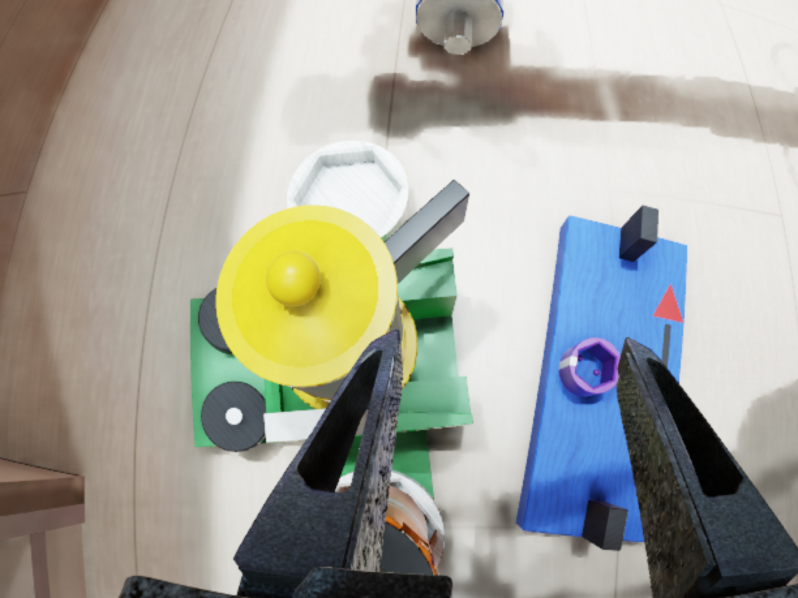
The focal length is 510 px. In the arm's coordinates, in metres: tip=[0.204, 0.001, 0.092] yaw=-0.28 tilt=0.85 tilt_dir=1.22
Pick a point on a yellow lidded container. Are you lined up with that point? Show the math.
Yellow lidded container: pixel (284, 293)
Going straight down, the gripper lands at: (459, 399)
Gap right in the picture ≈ -0.071 m
Gap up in the picture ≈ 0.023 m
Picture right, in the arm's axes = (cos(yaw), sin(yaw)) = (cos(-0.28), sin(-0.28)) = (0.961, -0.276)
Picture up, in the arm's axes = (-sin(yaw), cos(yaw)) = (0.276, 0.961)
Move = gap right × picture right + gap up × picture up = -0.071 × (0.961, -0.276) + 0.023 × (0.276, 0.961) = (-0.062, 0.042) m
Target = tip + move = (0.204, 0.001) + (-0.062, 0.042) = (0.142, 0.043) m
Length of the move = √((-0.062)² + 0.042²) = 0.075 m
Lined up (within 0.02 m)? 0.075 ≥ 0.02, so no
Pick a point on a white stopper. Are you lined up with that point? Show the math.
White stopper: pixel (475, 17)
Going straight down, the gripper lands at: (459, 399)
Gap right in the picture ≈ 0.003 m
Gap up in the picture ≈ 0.339 m
Picture right, in the arm's axes = (cos(yaw), sin(yaw)) = (cos(-0.28), sin(-0.28)) = (0.961, -0.276)
Picture up, in the arm's axes = (-sin(yaw), cos(yaw)) = (0.276, 0.961)
Move = gap right × picture right + gap up × picture up = 0.003 × (0.961, -0.276) + 0.339 × (0.276, 0.961) = (0.096, 0.325) m
Target = tip + move = (0.204, 0.001) + (0.096, 0.325) = (0.300, 0.326) m
Length of the move = √(0.096² + 0.325²) = 0.339 m
Lined up (within 0.02 m)? 0.339 ≥ 0.02, so no
